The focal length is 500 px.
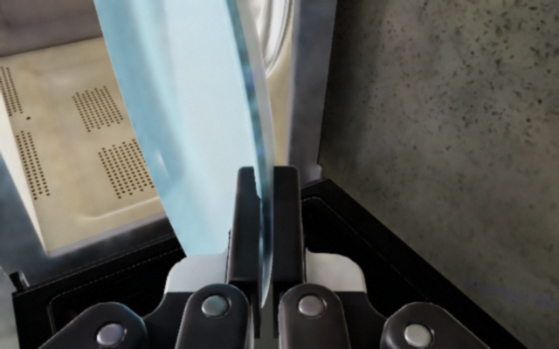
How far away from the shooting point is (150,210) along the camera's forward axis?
15.34 inches

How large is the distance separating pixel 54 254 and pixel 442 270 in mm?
282

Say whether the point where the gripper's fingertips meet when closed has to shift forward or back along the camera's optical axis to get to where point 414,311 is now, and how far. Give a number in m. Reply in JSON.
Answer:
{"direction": "back", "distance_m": 0.044}

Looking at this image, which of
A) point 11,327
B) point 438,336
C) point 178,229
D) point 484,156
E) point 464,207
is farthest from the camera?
point 11,327

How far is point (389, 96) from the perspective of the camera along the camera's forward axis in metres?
0.36

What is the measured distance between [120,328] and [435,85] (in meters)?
0.27

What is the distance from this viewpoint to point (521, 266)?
300 millimetres

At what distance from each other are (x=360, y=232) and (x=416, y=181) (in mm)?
55

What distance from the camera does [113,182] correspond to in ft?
1.40

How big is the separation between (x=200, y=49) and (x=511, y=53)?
0.17 m

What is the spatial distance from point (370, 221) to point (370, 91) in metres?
0.10

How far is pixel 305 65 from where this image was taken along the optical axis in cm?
36.0

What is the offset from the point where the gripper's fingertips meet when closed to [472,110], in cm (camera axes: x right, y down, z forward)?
(11.7, -4.3, 16.2)

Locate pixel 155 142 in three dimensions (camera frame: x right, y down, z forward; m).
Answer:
(-0.072, -0.019, 0.290)

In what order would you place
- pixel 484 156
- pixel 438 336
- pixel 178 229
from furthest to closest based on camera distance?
pixel 484 156
pixel 178 229
pixel 438 336

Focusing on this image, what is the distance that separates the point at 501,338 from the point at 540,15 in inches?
7.07

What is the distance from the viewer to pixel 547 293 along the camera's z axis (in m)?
0.29

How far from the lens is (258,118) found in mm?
106

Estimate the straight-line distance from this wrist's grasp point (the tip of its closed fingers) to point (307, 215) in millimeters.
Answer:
264

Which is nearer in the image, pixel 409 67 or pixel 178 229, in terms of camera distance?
pixel 178 229

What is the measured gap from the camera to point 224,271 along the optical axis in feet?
0.34

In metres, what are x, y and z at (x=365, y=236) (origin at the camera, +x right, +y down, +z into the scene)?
(0.063, 0.045, 0.367)

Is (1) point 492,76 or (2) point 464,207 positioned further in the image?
(2) point 464,207

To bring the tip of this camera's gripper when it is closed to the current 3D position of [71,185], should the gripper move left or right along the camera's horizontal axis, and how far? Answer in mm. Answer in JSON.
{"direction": "left", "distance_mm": 171}

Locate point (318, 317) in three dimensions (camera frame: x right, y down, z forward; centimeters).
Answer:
(0.7, 2.5, 8.9)

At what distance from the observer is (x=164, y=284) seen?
13.64 inches

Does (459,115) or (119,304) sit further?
(459,115)
